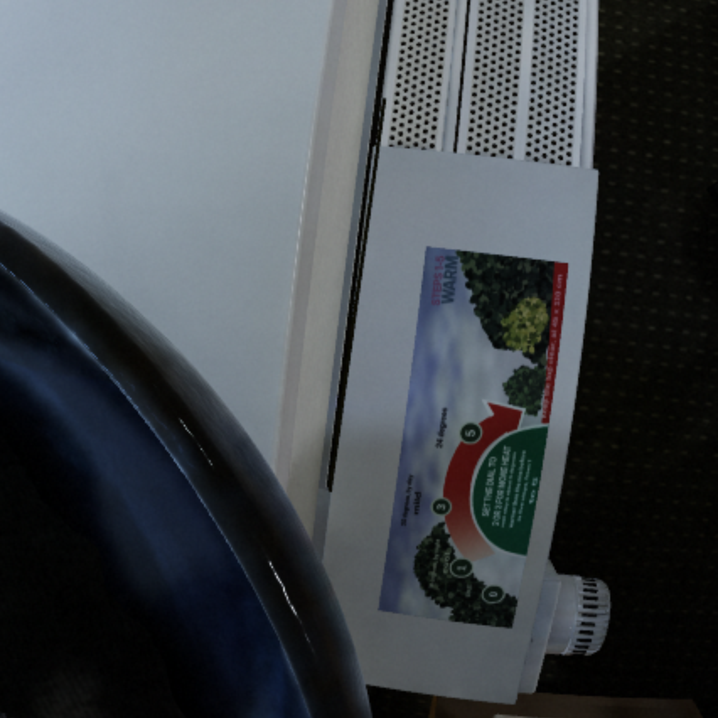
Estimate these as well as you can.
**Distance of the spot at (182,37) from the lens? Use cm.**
18.2 centimeters

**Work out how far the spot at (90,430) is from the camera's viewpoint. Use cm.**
12.3 centimeters

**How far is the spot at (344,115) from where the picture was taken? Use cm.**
29.8 centimeters

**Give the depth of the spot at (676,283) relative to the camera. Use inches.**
35.0 inches

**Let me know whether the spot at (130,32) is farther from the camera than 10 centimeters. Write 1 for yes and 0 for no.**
1

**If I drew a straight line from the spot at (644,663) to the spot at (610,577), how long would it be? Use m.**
0.172 meters

